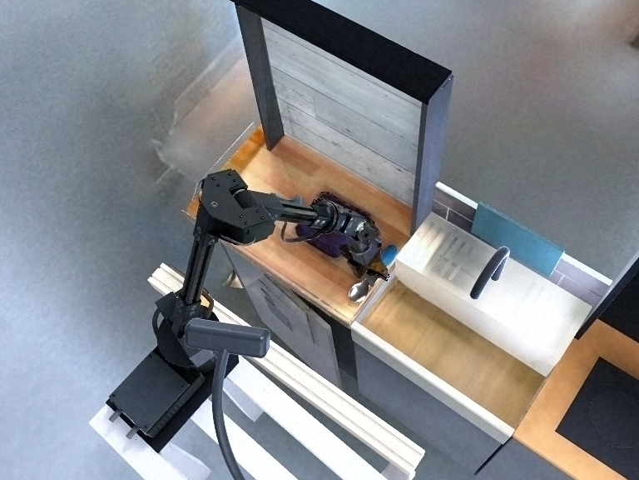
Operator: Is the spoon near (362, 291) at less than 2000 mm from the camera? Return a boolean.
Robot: true
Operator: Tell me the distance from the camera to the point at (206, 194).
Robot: The depth is 825 mm.
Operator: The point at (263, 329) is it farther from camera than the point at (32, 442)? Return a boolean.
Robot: false
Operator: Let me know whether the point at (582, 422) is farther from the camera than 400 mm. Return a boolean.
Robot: true
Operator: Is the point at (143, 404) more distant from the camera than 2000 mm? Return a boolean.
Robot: false
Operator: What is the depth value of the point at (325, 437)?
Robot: 1034 mm, roughly.
